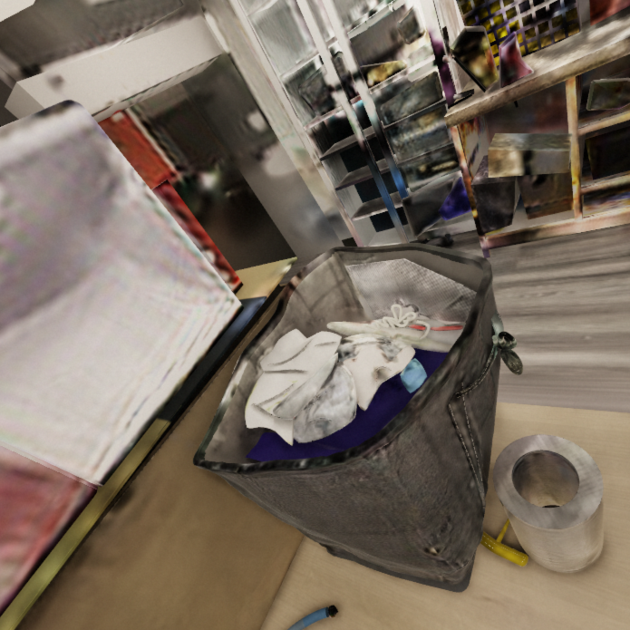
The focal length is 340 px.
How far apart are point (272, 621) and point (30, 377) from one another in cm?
47.4

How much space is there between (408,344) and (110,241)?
0.378 metres

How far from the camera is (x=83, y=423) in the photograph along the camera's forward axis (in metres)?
0.380

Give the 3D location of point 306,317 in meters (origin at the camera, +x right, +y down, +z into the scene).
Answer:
(0.001, 0.022, 0.572)

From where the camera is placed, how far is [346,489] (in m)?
0.302

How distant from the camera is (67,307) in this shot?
1.266 feet

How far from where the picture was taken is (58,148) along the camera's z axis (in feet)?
1.313

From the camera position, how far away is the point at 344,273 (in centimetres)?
66.1

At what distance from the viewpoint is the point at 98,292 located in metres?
0.406

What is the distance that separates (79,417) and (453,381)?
1.234 ft

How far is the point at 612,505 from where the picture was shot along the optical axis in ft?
1.142

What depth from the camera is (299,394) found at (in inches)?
15.70

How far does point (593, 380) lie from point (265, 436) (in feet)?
5.029

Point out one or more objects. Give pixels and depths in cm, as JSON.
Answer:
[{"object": "large box", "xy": [53, 291], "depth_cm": 38.0}, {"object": "shirt", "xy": [283, 403], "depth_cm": 40.1}, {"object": "grey metal cylinder", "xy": [579, 494], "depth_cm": 26.9}]

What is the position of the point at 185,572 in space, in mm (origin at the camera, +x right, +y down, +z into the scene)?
(-154, 334, 414)

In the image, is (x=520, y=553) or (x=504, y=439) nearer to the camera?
(x=520, y=553)
